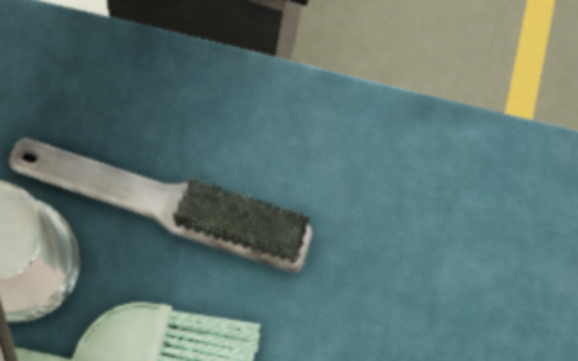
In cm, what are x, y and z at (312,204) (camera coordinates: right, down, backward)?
(1.6, 1.7, -70.9)

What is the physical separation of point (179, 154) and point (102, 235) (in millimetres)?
77

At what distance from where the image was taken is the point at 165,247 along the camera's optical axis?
2.263 ft

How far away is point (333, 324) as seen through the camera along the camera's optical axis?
68.2 centimetres

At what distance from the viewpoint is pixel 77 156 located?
2.279ft

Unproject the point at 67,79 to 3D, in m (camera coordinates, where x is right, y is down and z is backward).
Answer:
(-0.154, -0.070, -0.723)

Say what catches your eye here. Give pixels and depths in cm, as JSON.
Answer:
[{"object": "grey brush", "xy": [290, 236], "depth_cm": 66.6}]

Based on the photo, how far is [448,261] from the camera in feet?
2.310

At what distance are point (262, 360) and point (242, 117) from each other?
17.4cm

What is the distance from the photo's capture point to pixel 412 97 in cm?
74.3

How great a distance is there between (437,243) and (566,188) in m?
0.107

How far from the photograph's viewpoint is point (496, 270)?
0.705 meters

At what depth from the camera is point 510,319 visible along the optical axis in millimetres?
694

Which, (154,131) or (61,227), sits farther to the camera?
(154,131)

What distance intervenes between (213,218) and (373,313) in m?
0.126

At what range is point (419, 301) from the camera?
27.28 inches
